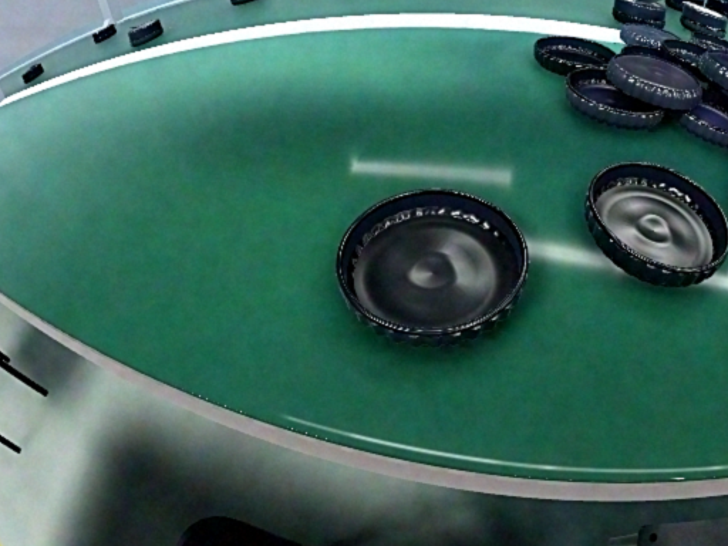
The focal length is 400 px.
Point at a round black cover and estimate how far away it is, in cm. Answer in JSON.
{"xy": [475, 265], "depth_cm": 12.2}
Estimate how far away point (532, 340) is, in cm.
10.3
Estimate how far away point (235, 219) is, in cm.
14.6
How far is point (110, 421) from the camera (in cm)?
77.3
